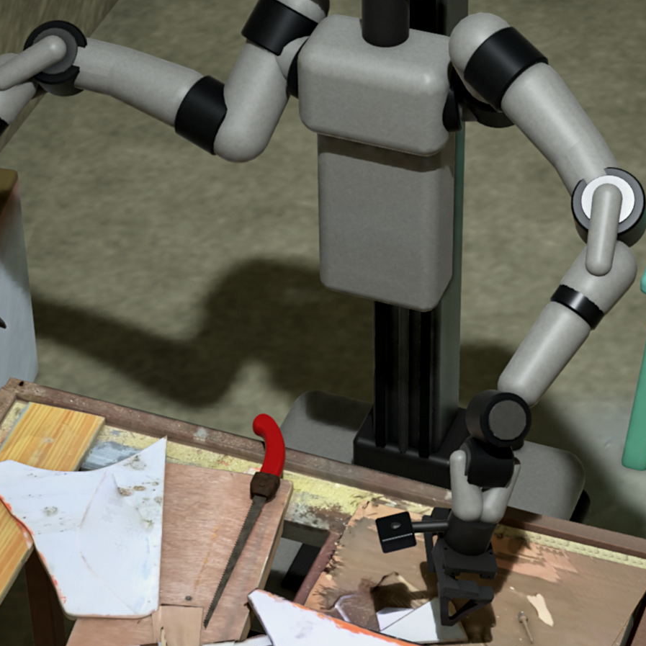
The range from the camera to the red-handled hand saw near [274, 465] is 3.39 meters.
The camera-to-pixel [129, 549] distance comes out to 3.31 meters.
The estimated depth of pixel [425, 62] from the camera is 3.28 meters.
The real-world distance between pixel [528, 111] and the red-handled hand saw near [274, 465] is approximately 0.59 meters.
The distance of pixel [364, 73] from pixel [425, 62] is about 0.08 meters.
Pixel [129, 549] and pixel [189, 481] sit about 0.15 meters from each other.
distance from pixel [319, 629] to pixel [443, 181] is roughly 0.62 meters
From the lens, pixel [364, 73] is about 3.29 meters away.
